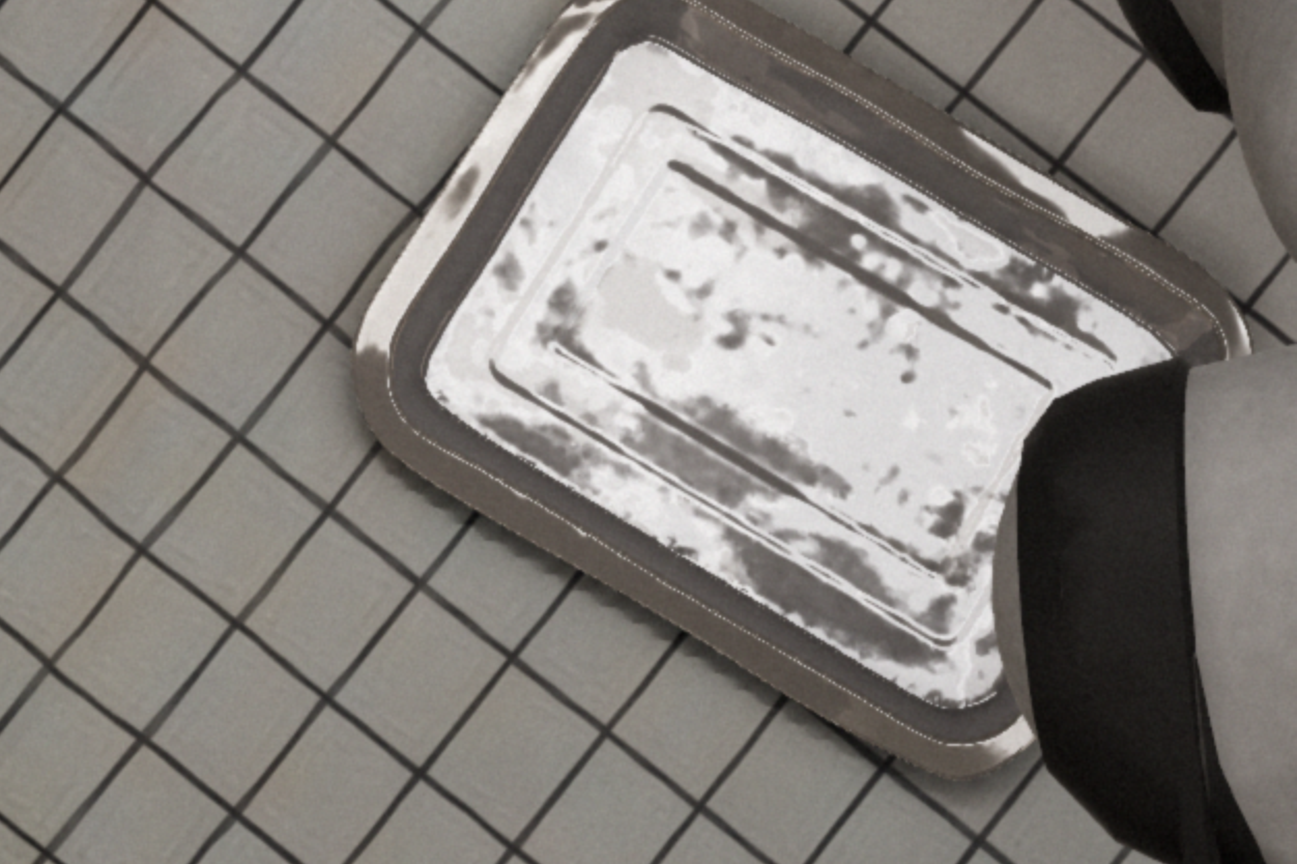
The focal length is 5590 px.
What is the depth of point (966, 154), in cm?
181.1
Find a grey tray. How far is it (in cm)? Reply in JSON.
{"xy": [618, 359], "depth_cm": 181.4}
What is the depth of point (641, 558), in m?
1.789
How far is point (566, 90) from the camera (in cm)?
182.5
